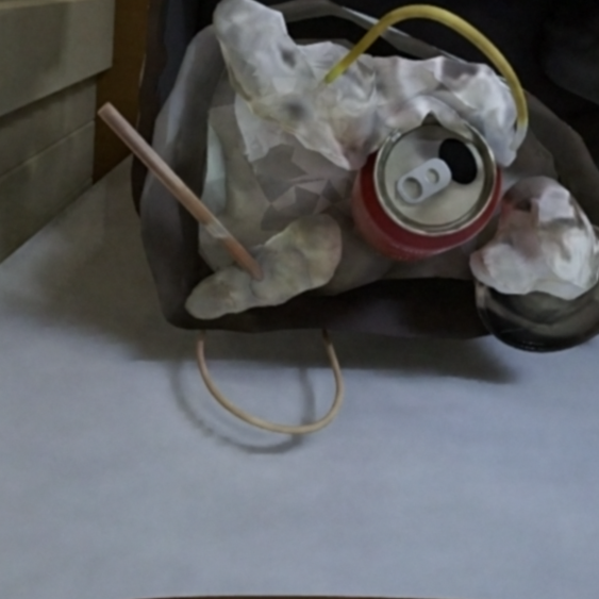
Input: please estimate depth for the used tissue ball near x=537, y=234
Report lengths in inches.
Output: roughly 15.9 in
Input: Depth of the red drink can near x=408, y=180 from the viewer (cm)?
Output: roughly 36.2 cm
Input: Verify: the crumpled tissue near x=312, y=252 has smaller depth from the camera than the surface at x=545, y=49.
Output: yes
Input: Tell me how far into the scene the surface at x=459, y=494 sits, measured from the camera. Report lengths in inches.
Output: roughly 15.1 in
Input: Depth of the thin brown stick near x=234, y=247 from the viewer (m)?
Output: roughly 0.393 m
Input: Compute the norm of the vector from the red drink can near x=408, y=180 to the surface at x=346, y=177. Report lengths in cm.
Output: roughly 10.0 cm
